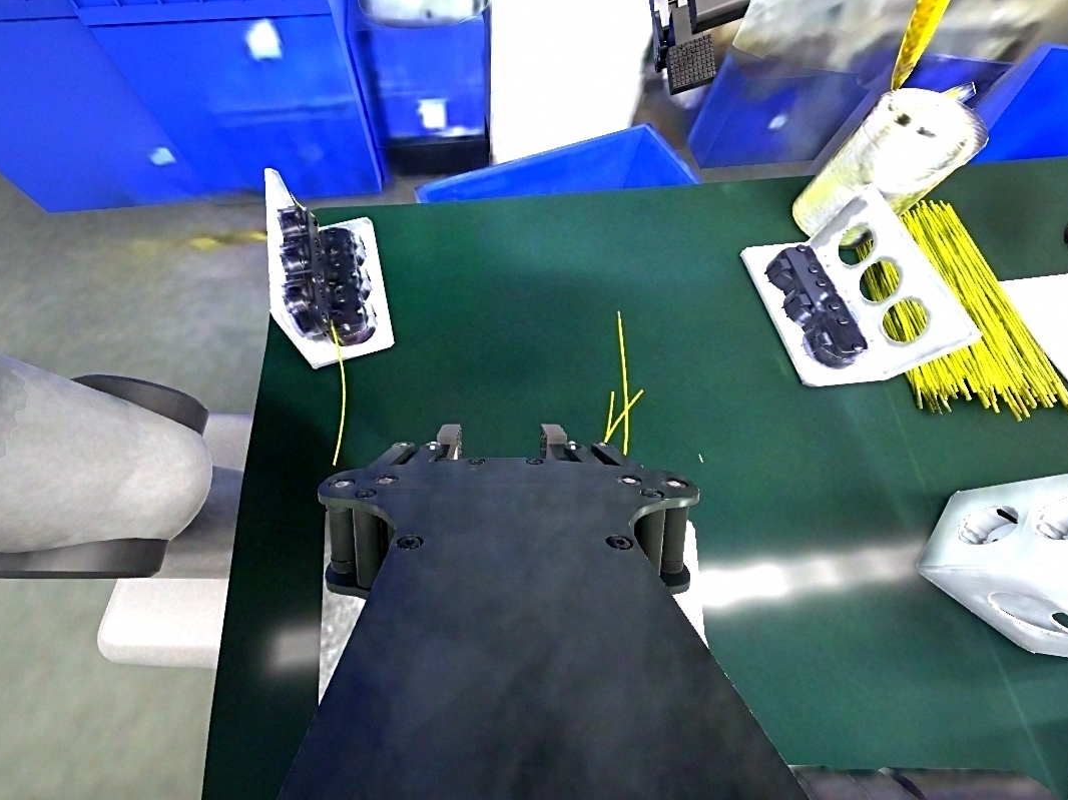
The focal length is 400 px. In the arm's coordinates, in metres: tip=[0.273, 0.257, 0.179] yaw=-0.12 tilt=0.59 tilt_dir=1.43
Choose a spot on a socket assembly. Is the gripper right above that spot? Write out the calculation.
Socket assembly: at (823, 340)
Going straight down, the gripper lands at: (492, 512)
Offset right in the image: about 0.327 m
Offset up in the image: about 0.161 m
Image right, in the arm's axes = (cos(yaw), sin(yaw)) = (cos(-0.12), sin(-0.12)) = (0.993, -0.120)
Image up, in the arm's axes = (-sin(yaw), cos(yaw)) = (0.120, 0.993)
Move = offset right * image right + offset up * image up = 0.327 * (0.993, -0.120) + 0.161 * (0.120, 0.993) = (0.344, 0.121) m
New position = tip + move = (0.273, 0.257) + (0.344, 0.121) = (0.617, 0.378) m
Length of the move = sqrt(0.344^2 + 0.121^2) = 0.365 m
Lined up (within 0.02 m)? 0.365 >= 0.02, so no
